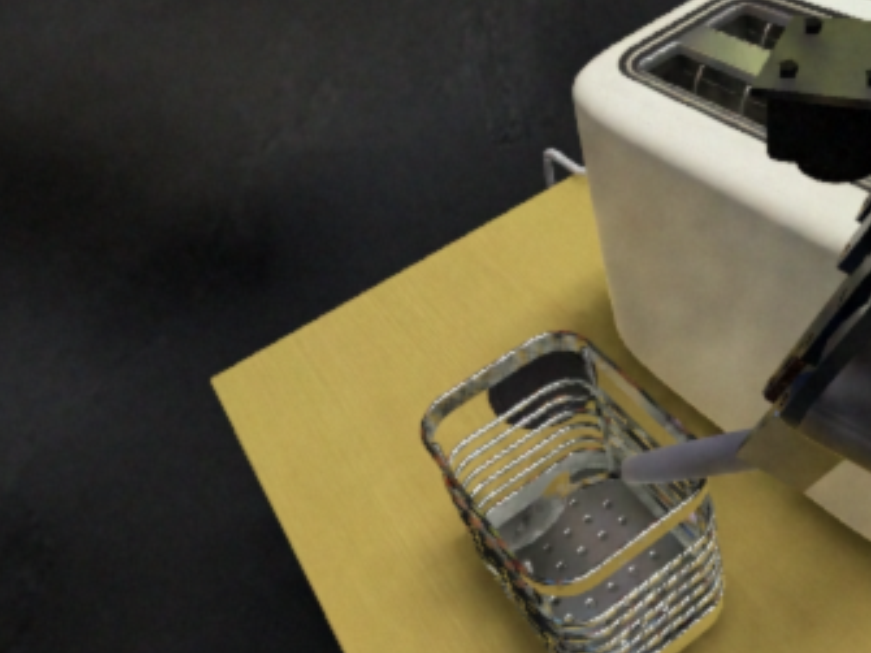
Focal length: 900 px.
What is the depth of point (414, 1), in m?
0.597
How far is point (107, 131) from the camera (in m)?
0.475
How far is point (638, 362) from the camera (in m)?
0.479
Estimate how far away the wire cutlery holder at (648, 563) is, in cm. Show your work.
Real size ≈ 13.3 cm
Edges: (491, 364), (691, 640)
Apparent size = √((691 − 491)² + (640 − 364)²) = 341 px
Distance = focal length × real size ÷ apparent size = 900 × 13.3 ÷ 341 = 35.1 cm
